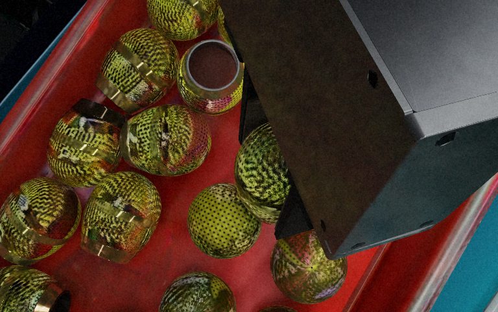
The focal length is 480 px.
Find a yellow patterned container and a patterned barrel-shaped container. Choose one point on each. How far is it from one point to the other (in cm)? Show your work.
Yellow patterned container: at (186, 147), depth ≈ 34.4 cm
Patterned barrel-shaped container: at (121, 211), depth ≈ 33.7 cm
Offset across the image ≈ 6.3 cm
Depth offset = 34.4 - 33.7 = 0.7 cm
Distance = √(offset across the image² + depth offset²) = √(6.3² + 0.7²) = 6.3 cm
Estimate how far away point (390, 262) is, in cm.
36.1
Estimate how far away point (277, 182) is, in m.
0.247
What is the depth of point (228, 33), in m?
0.235
